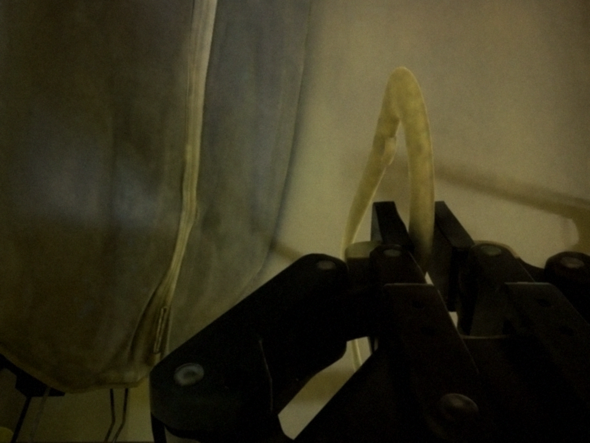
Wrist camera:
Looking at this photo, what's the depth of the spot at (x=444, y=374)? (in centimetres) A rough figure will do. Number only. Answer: 8
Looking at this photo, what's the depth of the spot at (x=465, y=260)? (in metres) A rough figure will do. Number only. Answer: 0.14
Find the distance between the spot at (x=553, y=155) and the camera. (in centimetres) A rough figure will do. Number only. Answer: 58
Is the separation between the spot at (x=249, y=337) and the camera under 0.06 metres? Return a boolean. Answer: False
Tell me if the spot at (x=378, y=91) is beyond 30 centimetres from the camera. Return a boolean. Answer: True
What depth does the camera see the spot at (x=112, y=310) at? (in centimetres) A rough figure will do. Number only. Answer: 32
